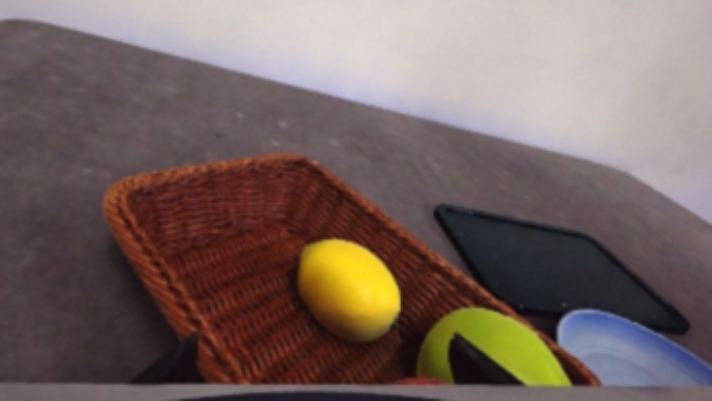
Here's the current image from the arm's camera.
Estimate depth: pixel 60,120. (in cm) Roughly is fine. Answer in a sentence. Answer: It's roughly 38 centimetres from the lens.
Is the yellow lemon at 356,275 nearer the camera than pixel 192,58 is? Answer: yes
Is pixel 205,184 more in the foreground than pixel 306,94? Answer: yes
